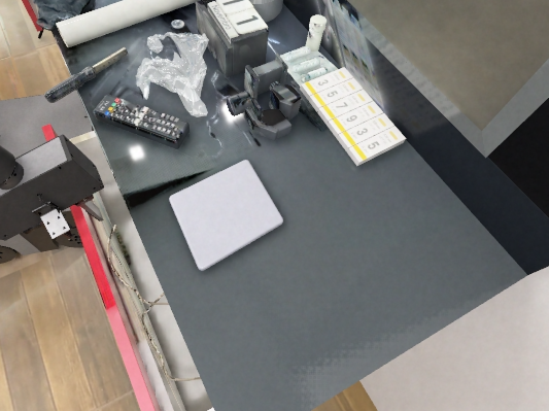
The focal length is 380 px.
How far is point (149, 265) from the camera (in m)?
0.789
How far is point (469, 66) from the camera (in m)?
0.464
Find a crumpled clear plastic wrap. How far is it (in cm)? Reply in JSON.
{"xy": [190, 72], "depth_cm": 66.3}
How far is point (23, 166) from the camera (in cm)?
46.2
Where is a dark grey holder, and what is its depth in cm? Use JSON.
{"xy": [280, 109], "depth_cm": 61.3}
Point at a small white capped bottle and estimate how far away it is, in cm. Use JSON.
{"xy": [312, 39], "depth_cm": 68.7}
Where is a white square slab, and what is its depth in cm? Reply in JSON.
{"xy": [249, 211], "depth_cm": 53.7}
